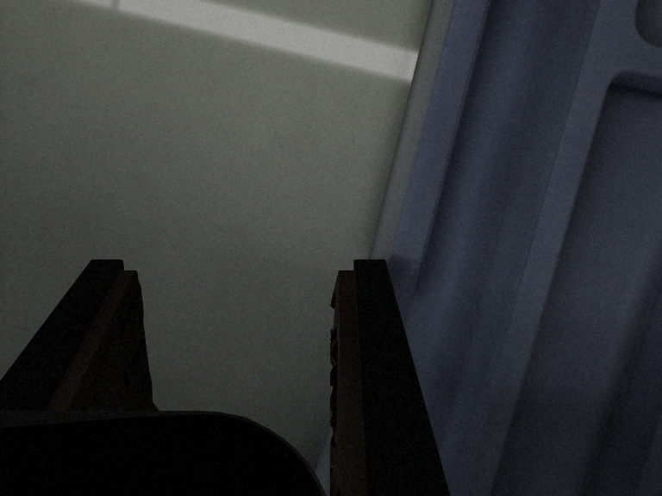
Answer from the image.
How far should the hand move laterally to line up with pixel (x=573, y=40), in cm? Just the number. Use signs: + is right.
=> +7.7
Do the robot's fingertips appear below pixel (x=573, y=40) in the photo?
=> Yes
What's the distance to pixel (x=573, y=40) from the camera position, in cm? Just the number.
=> 21.1
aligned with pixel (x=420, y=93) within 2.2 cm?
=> No
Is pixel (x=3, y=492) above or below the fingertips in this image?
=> Below
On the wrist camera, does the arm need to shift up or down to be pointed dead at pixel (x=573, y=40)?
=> up
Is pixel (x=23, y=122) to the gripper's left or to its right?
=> left
